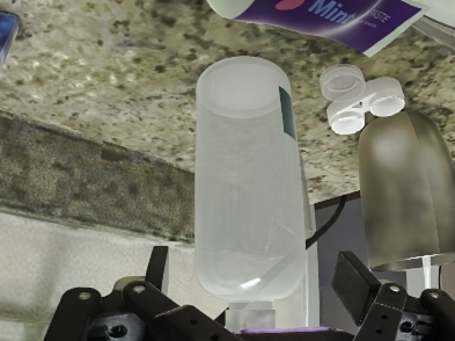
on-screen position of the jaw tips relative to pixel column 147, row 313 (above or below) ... above
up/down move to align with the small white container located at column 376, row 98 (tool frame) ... up: 9 cm
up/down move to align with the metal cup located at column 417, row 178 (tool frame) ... up: 4 cm
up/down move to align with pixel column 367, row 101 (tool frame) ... up: 8 cm
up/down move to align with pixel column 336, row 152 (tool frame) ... up: 4 cm
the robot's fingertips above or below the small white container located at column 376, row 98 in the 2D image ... below
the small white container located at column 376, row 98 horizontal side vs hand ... right
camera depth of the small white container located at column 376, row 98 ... 18 cm
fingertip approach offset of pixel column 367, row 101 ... 5 cm
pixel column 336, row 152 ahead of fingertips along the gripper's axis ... 13 cm
